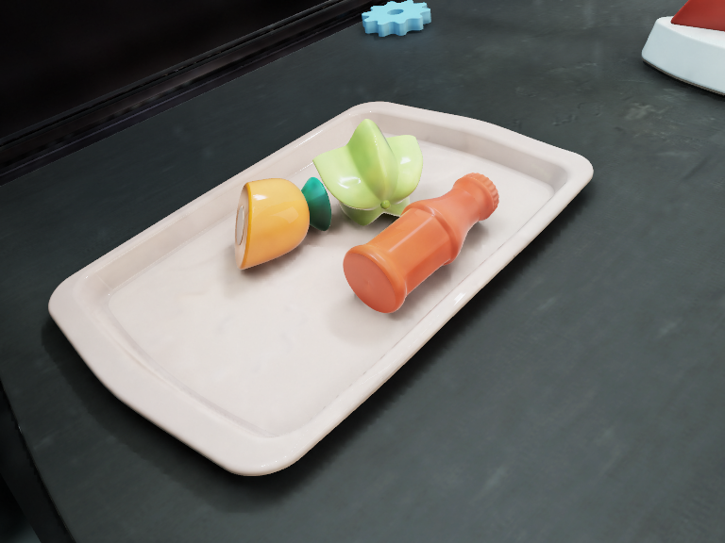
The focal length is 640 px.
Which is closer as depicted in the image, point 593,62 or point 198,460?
point 198,460

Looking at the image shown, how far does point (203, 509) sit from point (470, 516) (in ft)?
0.267

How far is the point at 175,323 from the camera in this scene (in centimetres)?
26.2

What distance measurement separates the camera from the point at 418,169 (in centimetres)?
28.5

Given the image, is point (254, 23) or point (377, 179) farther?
point (254, 23)

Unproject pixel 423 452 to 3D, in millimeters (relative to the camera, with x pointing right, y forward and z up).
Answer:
(19, 204, -58)

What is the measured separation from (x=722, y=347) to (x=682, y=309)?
2.1cm

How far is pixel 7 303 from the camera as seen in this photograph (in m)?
0.291

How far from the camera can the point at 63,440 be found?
0.737 ft

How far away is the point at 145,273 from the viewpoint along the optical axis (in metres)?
0.292

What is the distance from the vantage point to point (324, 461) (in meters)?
0.206

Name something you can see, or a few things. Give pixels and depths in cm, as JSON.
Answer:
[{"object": "blue gear shaped toy", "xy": [376, 22], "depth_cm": 49.2}, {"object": "orange toy", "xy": [264, 207], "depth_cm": 26.5}, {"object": "toy bottle", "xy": [429, 243], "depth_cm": 24.7}, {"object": "green toy food", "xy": [364, 190], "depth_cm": 27.9}]

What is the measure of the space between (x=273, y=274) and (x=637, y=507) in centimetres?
16.4

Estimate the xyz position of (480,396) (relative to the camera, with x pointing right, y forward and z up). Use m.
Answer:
(0.040, 0.218, -0.043)

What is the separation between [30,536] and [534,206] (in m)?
0.234

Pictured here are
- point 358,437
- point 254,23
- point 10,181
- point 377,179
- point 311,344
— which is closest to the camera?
point 358,437

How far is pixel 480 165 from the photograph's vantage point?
0.327 meters

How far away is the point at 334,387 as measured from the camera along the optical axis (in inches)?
8.90
